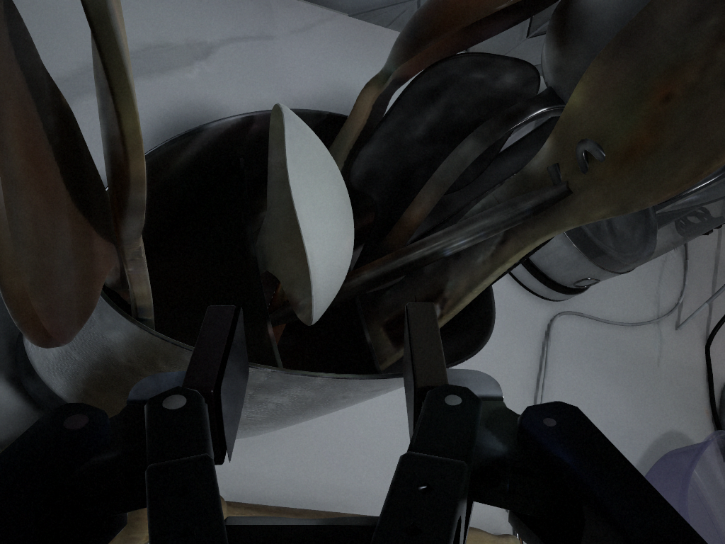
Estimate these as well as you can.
Please tell me whether the white utensil at pixel (x=304, y=261) or the light wooden utensil at pixel (x=112, y=44) is farther from the camera.
=> the white utensil
Out of the spot at pixel (x=76, y=280) and the thin cable at pixel (x=638, y=324), which one is the farther away?
=> the thin cable at pixel (x=638, y=324)
Could you estimate how far the spot at pixel (x=369, y=117) is from the camera?
=> 306 mm
How far is the spot at pixel (x=487, y=199) from me, looking through this camera?
=> 297 mm
Between the spot at pixel (x=502, y=398) and the spot at pixel (x=578, y=136), which is at greater depth?
=> the spot at pixel (x=578, y=136)
How far back from the lens is the spot at pixel (x=689, y=119)?
=> 234 mm
